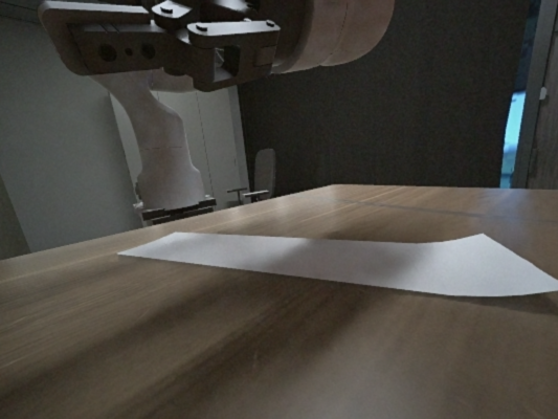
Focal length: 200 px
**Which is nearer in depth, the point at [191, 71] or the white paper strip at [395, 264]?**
point at [191, 71]

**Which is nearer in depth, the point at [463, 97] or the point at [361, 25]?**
point at [361, 25]

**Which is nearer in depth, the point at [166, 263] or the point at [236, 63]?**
point at [236, 63]

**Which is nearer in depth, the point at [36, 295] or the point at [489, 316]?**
point at [489, 316]

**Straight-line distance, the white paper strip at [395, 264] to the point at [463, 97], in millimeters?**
1604

